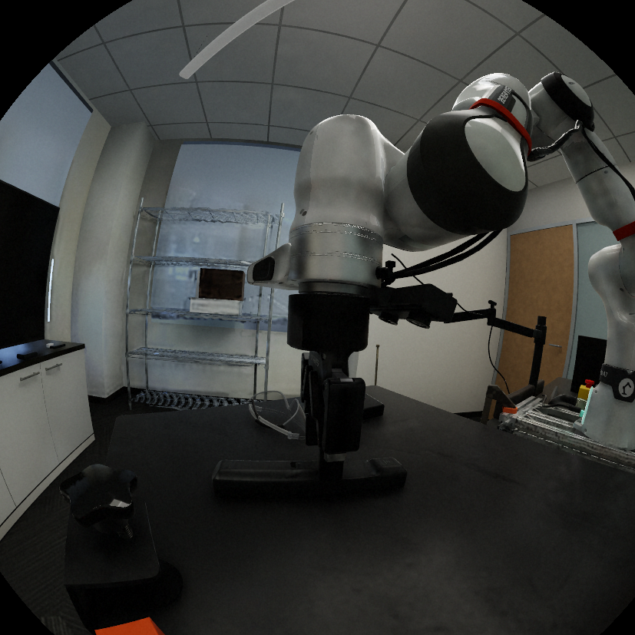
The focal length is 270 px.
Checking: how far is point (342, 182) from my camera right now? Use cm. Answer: 20.9
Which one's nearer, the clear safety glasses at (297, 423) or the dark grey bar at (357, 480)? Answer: dark grey bar
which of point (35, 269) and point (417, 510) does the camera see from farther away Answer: point (35, 269)
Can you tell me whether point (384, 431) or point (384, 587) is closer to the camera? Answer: point (384, 587)
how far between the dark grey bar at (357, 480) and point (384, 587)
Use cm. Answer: 12.5
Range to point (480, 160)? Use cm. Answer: 13.5
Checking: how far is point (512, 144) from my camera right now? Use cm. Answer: 14.2
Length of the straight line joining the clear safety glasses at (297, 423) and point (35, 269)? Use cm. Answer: 180.1
